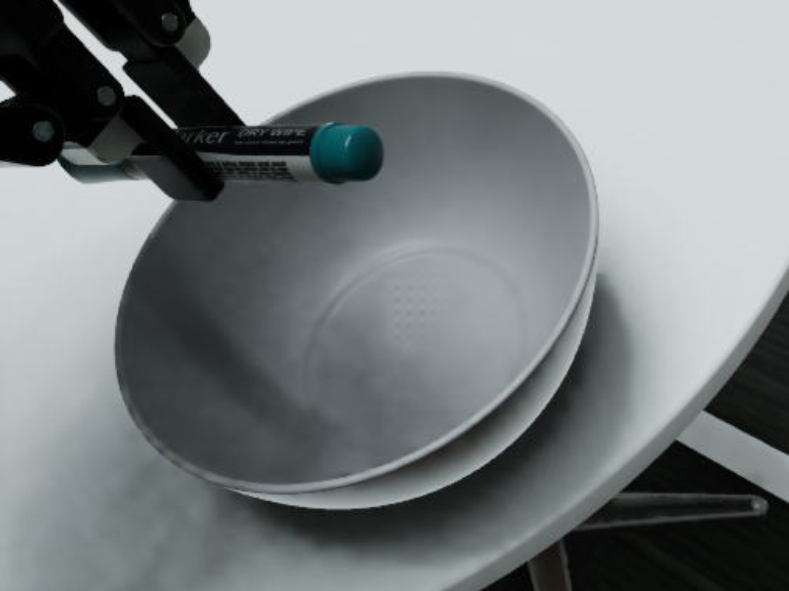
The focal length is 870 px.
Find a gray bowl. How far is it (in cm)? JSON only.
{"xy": [255, 374], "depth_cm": 33.7}
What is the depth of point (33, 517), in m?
0.343
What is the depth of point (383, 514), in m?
0.304
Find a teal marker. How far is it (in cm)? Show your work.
Location: (282, 160)
Opposite edges: (277, 124), (277, 183)
Apparent span = 183 − 124 = 59 px
Actual span ≈ 1.6 cm
Distance = focal length × actual span ÷ apparent span = 870 × 1.6 ÷ 59 = 23.6 cm
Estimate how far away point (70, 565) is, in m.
0.325
